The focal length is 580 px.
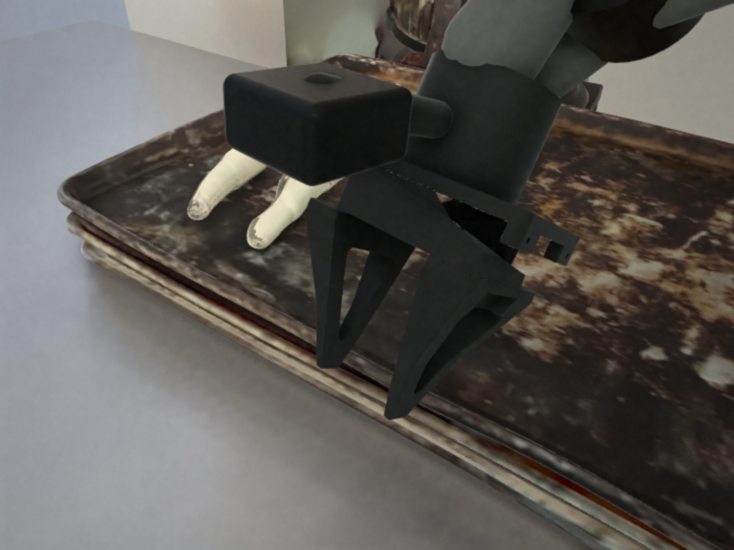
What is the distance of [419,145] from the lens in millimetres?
222

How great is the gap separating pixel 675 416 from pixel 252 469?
265 millimetres

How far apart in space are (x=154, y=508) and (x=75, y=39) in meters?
1.007

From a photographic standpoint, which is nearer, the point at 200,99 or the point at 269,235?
the point at 269,235

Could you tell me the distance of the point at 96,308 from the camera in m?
0.483

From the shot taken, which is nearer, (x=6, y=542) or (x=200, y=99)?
(x=6, y=542)

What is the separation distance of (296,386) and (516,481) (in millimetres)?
165

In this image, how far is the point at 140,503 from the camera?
0.347 meters

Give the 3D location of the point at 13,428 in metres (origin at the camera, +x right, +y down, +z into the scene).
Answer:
(-0.237, 0.103, 0.387)

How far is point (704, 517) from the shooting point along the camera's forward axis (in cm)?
30.2

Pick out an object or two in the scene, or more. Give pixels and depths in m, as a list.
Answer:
- white dough rope (212, 192): 0.502 m

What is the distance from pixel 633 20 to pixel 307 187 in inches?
13.67

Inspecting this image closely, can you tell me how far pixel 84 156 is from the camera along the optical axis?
0.700 m

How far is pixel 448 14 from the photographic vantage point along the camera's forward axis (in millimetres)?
760

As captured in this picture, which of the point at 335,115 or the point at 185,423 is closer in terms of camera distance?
the point at 335,115

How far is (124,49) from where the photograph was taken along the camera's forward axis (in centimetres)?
102.7

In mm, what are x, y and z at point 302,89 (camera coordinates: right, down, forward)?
(-18, -51, 158)

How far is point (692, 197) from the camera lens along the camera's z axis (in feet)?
1.811
